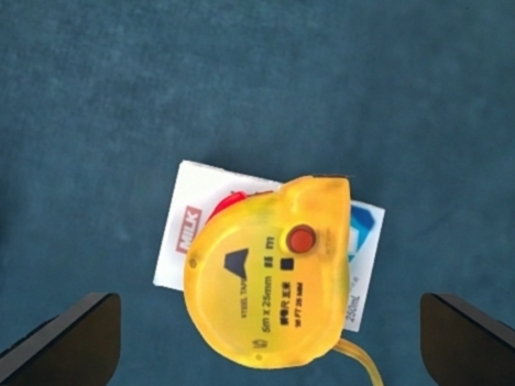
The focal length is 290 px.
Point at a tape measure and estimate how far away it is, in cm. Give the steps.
Pixel: (262, 282)
Edges: (198, 329), (347, 303)
Size in the image = √((347 - 198)² + (329 - 303)²) = 151 px
Physical size ≈ 5.8 cm
Distance from the camera = focal length × physical size / size in the image = 290 × 5.8 / 151 = 11.1 cm
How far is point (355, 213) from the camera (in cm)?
14.5
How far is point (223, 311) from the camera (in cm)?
10.8
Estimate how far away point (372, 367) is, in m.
0.132
